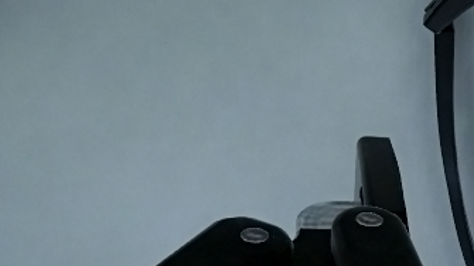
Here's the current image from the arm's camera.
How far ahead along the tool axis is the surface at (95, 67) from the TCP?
About 75 millimetres along the axis.
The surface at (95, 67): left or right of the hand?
For the surface at (95, 67), it's left.
